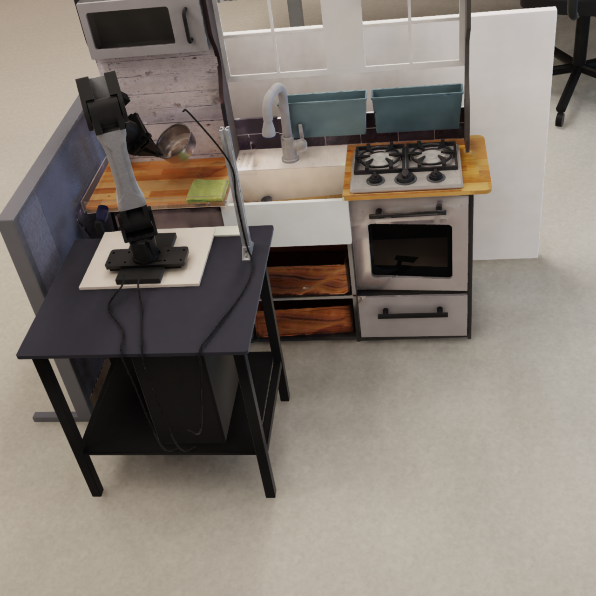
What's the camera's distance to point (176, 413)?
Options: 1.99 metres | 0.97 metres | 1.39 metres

1.99 metres

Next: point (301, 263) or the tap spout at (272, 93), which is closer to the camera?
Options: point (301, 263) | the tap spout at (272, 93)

the tap spout at (272, 93)

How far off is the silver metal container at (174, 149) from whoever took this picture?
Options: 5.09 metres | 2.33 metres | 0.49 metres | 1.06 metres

2.33 metres

